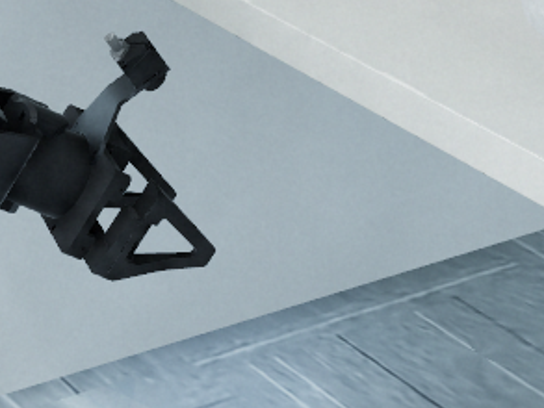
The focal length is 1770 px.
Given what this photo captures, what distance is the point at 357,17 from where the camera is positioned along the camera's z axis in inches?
29.59

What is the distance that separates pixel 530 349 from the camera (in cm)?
201.4

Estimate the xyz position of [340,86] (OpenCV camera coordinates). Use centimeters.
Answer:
(2.8, -4.8, 71.9)

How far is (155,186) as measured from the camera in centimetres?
110.7

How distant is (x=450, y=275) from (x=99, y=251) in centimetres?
109.8

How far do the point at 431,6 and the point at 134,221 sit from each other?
37.6cm

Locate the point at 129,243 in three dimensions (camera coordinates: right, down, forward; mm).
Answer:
(-90, 25, 1108)

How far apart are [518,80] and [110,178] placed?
0.44 meters

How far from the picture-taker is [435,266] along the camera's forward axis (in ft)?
7.13

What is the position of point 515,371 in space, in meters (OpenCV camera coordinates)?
(0.270, 0.187, 1.967)

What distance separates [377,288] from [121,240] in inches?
40.54

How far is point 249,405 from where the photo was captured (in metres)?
1.85

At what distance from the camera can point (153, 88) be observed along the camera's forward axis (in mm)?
1123

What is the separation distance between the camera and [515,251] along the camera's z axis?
7.327 feet

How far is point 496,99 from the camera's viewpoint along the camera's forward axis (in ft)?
2.25

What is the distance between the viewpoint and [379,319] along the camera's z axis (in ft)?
6.69

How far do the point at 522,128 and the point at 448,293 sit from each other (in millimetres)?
1464
